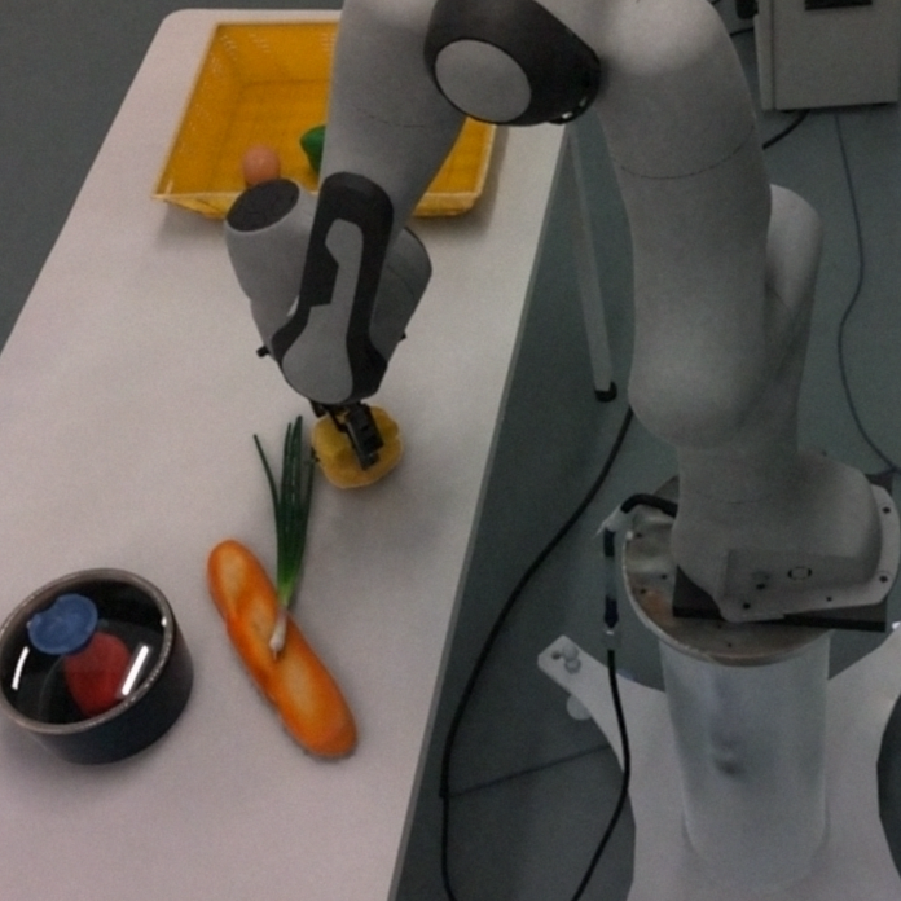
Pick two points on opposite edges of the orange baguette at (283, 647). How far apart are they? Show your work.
Real size ≈ 6.3 cm
Opposite edges: (247, 670), (304, 634)
Size in the image = √((304 - 247)² + (670 - 634)²) = 67 px
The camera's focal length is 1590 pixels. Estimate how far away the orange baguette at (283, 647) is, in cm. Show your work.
Depth = focal length · real size / size in the image = 1590 · 6.3 / 67 = 149.5 cm
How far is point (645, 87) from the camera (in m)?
1.081
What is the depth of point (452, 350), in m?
1.768
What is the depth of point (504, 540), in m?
2.516
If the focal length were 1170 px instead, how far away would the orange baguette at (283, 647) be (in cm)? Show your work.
Depth = focal length · real size / size in the image = 1170 · 6.3 / 67 = 110.0 cm
